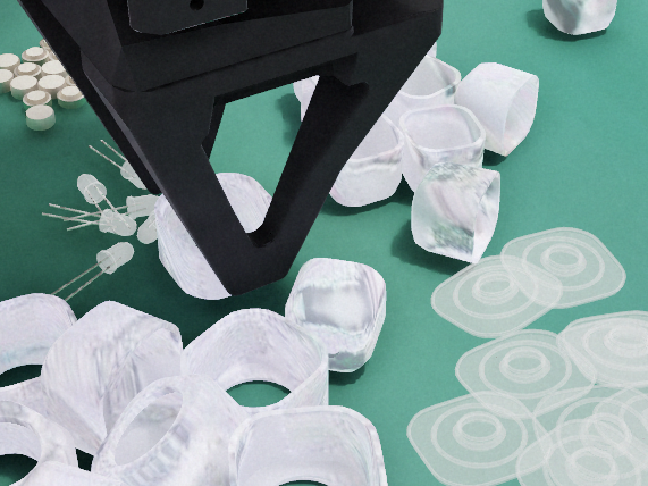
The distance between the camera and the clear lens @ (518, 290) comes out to 28.9 cm.
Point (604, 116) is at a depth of 35.8 cm.
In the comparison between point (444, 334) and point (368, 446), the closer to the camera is point (368, 446).
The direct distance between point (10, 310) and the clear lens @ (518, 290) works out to 11.1 cm.
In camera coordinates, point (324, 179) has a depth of 27.5 cm.
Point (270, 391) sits 27.6 cm from the camera.
